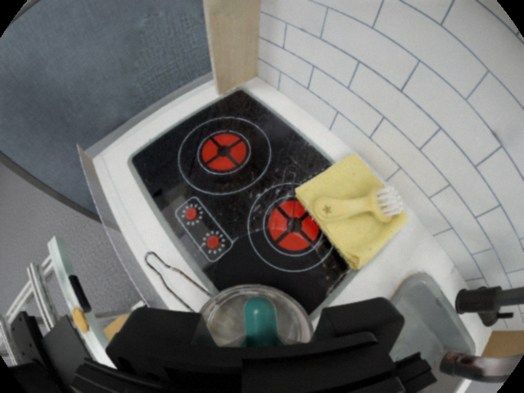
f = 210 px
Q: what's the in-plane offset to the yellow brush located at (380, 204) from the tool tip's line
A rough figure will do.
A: Move 12 centimeters right and 8 centimeters up.
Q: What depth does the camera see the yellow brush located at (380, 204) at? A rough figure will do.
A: The camera is 19 centimeters from the yellow brush located at (380, 204).
